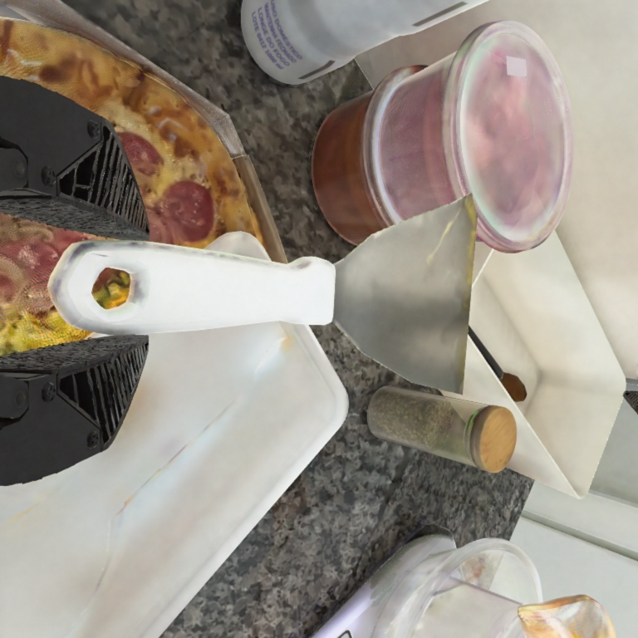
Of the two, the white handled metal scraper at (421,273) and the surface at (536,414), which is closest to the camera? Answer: the white handled metal scraper at (421,273)
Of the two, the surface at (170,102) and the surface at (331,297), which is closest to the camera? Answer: the surface at (331,297)
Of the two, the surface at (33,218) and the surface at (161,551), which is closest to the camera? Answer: the surface at (33,218)
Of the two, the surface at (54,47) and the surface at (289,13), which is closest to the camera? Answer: the surface at (54,47)
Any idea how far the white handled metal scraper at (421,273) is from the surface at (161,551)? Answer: ~237 millimetres
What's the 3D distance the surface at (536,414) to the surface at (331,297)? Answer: ~546 millimetres
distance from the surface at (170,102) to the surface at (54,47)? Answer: ~72 millimetres
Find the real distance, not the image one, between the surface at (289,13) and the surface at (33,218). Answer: ~292 millimetres
